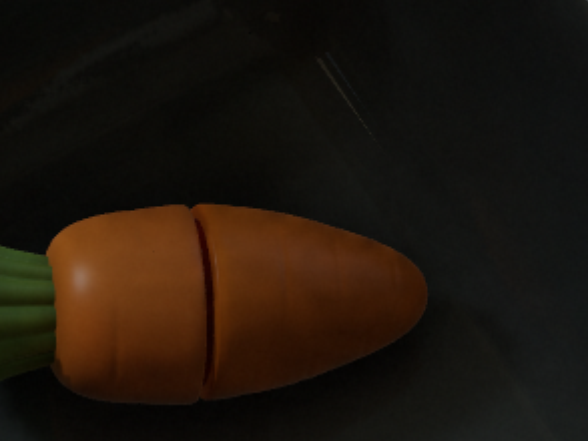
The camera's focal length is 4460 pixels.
the orange toy carrot @ <330, 285> camera range: 82.1 centimeters.
point <320, 219> distance from lens: 86.0 centimeters.
point <121, 87> depth: 87.0 centimeters.
range the orange toy carrot @ <330, 285> to point <320, 219>: 4.1 centimeters.
direct distance point <121, 87>–point <392, 291>: 7.8 centimeters.
